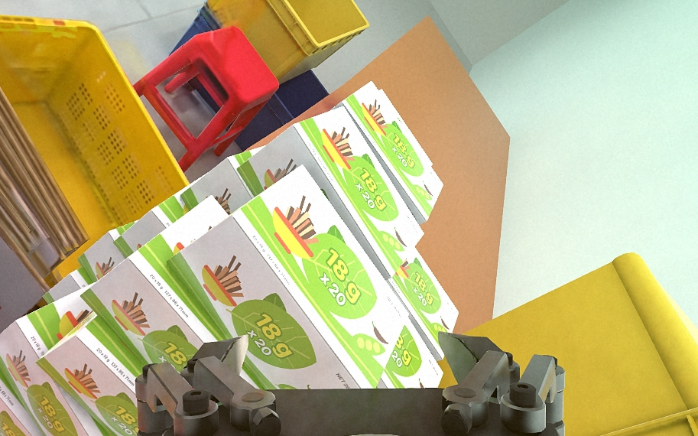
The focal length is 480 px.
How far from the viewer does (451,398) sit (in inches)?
4.54

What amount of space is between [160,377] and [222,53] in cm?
147.4

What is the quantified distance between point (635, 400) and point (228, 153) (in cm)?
172.5

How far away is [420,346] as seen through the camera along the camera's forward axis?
0.491 metres

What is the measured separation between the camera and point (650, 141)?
6.014 ft

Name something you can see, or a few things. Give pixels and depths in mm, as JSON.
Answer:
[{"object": "white green product box", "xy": [339, 311], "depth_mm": 303}, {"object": "red stool", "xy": [211, 55], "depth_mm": 1409}]

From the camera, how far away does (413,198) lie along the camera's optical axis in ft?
1.512

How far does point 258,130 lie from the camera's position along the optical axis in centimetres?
194.6

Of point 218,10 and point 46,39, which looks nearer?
point 46,39

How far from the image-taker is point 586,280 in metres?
0.658

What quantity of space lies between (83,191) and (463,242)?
118.0 cm

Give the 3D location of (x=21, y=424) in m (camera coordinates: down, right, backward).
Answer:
(0.171, -0.273, -0.392)

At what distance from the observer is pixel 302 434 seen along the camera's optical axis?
0.111 m

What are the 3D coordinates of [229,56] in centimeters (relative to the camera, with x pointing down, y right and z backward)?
(-50.2, -37.2, -147.6)

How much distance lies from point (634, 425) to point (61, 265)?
1178mm

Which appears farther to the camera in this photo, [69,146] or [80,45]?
[69,146]

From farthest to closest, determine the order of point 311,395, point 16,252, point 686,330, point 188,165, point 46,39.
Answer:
point 188,165
point 46,39
point 16,252
point 686,330
point 311,395

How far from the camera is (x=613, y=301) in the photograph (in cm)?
59.5
